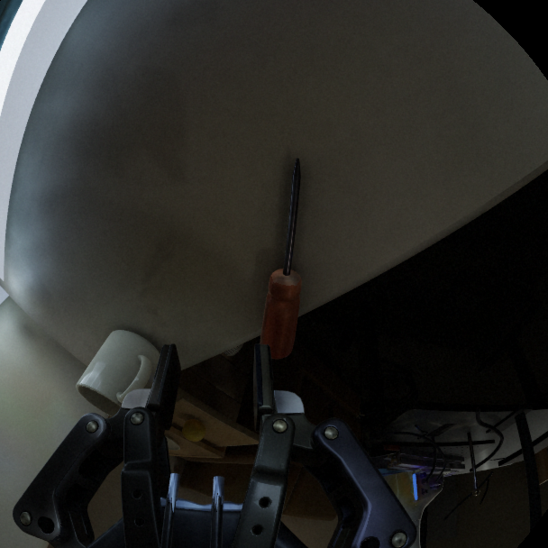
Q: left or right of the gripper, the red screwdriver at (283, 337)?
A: right
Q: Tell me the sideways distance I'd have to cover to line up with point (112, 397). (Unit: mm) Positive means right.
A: -132
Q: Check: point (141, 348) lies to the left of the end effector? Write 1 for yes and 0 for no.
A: 1
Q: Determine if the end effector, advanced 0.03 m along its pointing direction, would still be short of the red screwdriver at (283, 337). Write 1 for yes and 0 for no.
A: 1
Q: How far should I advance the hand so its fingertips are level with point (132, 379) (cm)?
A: 8.9
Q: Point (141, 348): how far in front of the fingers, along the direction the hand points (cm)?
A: 13.1
